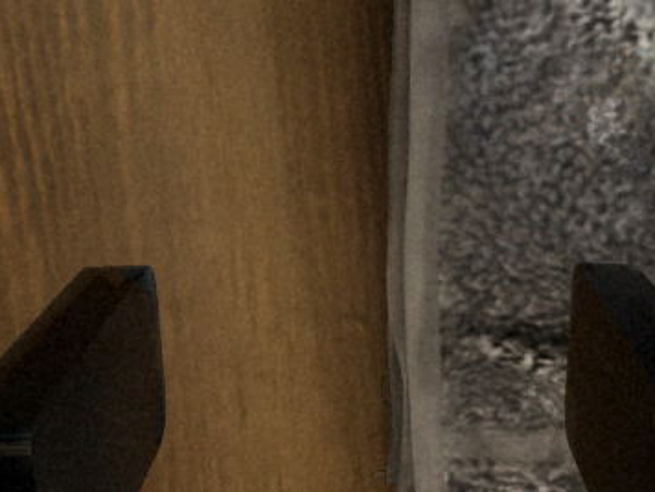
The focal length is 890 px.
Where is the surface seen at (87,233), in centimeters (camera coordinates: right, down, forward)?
(-4.8, -0.3, 18.2)

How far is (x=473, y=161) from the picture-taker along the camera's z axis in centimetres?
14.3

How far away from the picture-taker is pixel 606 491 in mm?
85

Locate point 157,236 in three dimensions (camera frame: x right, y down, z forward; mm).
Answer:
(-34, -2, 181)

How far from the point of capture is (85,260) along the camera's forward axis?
0.603 feet

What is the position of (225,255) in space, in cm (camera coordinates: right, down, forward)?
(-2.0, 0.2, 18.1)

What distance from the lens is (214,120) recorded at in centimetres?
17.3

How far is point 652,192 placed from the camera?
0.474 feet

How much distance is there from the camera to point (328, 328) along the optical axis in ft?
0.604

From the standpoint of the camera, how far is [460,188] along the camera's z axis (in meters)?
0.144

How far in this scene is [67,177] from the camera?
0.586ft

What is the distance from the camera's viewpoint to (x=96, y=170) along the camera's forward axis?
0.583ft
